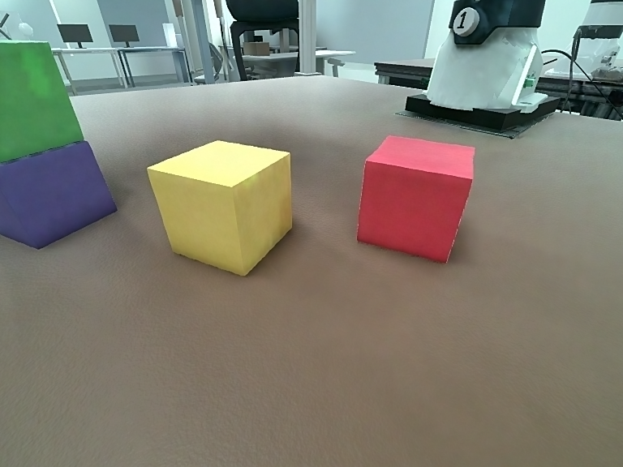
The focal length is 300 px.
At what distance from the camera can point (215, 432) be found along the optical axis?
111 mm

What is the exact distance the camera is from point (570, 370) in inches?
5.16

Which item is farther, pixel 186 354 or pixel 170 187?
pixel 170 187

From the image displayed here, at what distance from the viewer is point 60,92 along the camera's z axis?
19.6 centimetres

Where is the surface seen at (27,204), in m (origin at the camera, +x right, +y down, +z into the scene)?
(-0.181, -0.018, 0.193)

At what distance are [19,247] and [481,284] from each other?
0.302 m

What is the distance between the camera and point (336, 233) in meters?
0.221

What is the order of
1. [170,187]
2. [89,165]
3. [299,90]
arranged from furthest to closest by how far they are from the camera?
[299,90], [89,165], [170,187]

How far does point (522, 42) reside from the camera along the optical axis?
413 millimetres

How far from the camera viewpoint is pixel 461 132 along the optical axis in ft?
1.456

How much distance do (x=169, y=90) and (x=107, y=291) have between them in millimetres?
755

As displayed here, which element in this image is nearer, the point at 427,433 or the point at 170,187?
the point at 427,433

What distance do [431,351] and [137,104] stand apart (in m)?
0.700

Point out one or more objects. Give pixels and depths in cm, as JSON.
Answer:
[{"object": "red cube", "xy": [434, 192], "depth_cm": 17.0}, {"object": "blue-purple cube", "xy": [40, 183], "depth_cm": 19.6}, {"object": "yellow cube", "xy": [236, 187], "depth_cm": 15.1}]

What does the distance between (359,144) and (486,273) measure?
0.846ft

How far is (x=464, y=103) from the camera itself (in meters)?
0.456

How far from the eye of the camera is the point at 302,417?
0.115 m

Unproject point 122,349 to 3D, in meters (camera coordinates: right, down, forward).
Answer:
(-0.088, 0.054, 0.140)
